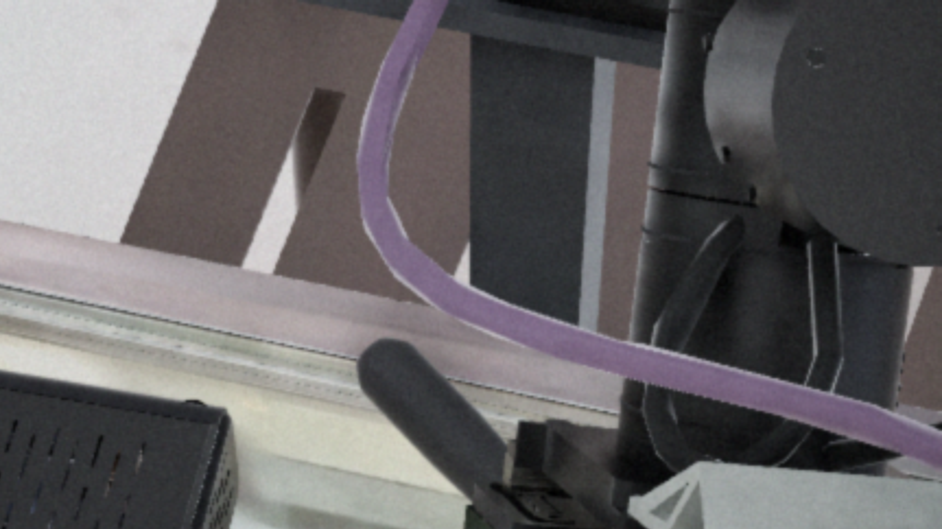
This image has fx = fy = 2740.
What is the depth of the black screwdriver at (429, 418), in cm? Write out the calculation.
Physical span ≈ 2.0 cm
Edge pixels: (408, 439), (458, 391)
Span in the image = √((458 − 408)² + (439 − 391)²) = 69 px
Depth = focal length × physical span / span in the image = 2740 × 2.0 / 69 = 79.4 cm
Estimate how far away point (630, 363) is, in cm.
44.1
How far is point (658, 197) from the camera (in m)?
0.564
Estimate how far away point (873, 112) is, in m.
0.472
